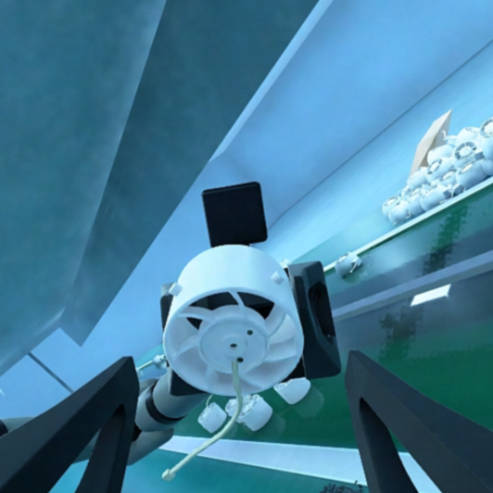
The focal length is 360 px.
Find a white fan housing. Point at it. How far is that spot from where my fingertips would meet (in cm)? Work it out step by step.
Where the fingertips would meet: pixel (241, 368), depth ≈ 11.7 cm
White fan housing: pixel (231, 340), depth ≈ 12.7 cm
Forward = object depth − fingertip depth = 12.7 − 11.7 = 1.0 cm
Right of the fingertips ≈ -0.3 cm
Down from the fingertips ≈ -0.8 cm
Distance = √(forward² + right² + down²) = √(1.0² + (-0.3)² + (-0.8)²) = 1.3 cm
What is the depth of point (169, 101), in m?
1.10
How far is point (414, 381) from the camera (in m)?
0.41
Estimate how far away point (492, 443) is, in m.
0.06
